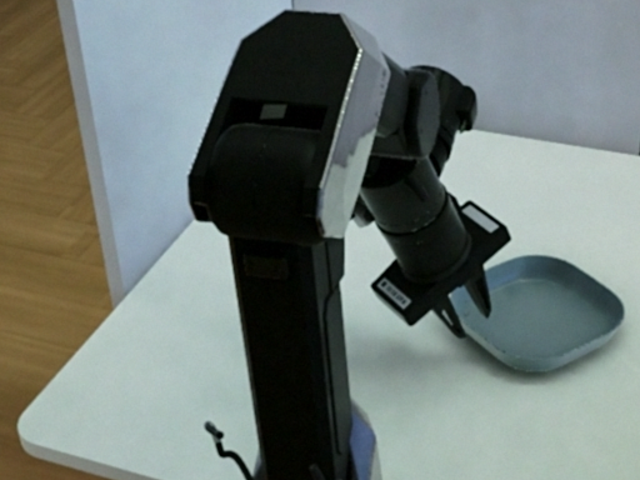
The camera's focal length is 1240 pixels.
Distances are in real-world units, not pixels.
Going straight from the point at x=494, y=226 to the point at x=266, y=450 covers 0.299 meters.
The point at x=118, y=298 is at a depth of 1.172 meters.
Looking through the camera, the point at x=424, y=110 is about 0.829 meters away.
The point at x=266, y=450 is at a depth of 0.768 meters.
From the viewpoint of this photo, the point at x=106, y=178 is 1.097 meters away.
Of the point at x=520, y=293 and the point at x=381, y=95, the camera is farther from the point at x=520, y=293.
